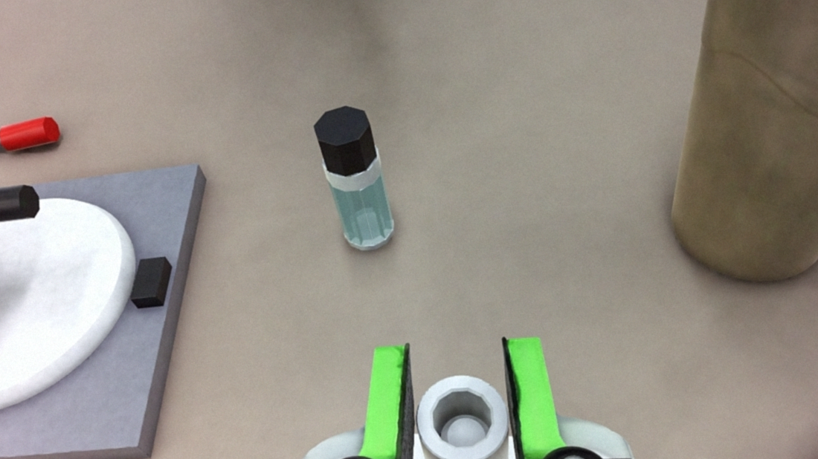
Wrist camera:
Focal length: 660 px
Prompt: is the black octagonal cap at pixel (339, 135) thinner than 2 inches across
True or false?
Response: True.

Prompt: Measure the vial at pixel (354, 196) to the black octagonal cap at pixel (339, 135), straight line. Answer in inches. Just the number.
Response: 1.4

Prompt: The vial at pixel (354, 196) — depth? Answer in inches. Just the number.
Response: 12.3

